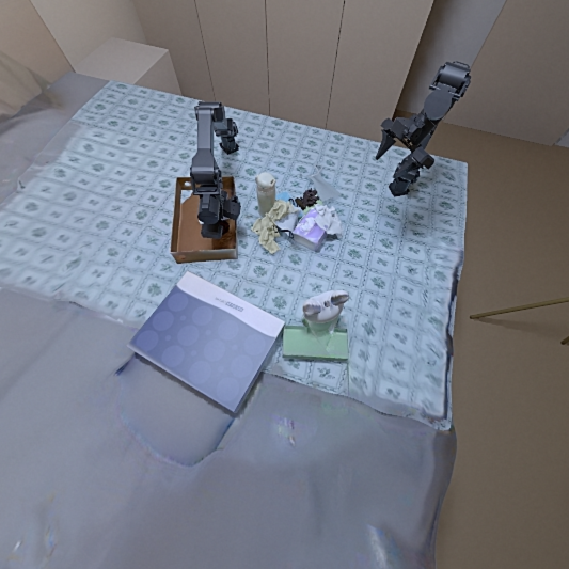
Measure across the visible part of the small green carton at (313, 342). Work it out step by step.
Real size ≈ 19.1 cm
Edges: (283, 341), (347, 344)
Size in pixels = √((347 − 283)² + (344 − 341)²) = 64 px
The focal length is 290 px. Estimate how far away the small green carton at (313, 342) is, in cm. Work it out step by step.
Depth = focal length × real size / size in pixels = 290 × 19.1 / 64 = 86.5 cm
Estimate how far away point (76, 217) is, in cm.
104.8
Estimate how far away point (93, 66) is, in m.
1.669
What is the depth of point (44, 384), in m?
0.793
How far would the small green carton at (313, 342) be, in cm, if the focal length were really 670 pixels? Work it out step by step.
Depth = focal length × real size / size in pixels = 670 × 19.1 / 64 = 200.0 cm
